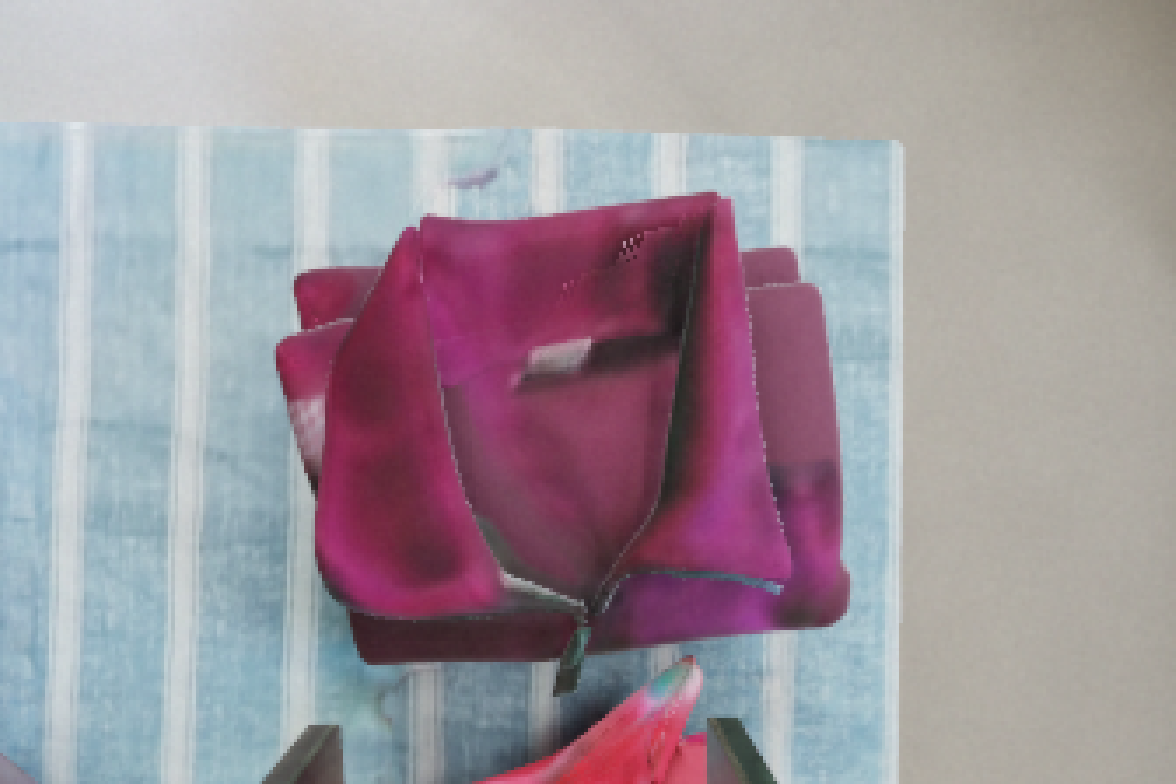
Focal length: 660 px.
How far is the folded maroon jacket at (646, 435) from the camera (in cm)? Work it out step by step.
Physical size: about 23.4 cm
Opposite edges: (308, 478), (836, 412)
Apparent size = sqrt((836 - 308)^2 + (478 - 412)^2) = 532 px
Depth = focal length * physical size / apparent size = 660 * 23.4 / 532 = 29.0 cm
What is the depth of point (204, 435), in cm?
42.0
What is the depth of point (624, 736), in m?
0.365
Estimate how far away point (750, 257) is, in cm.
33.3
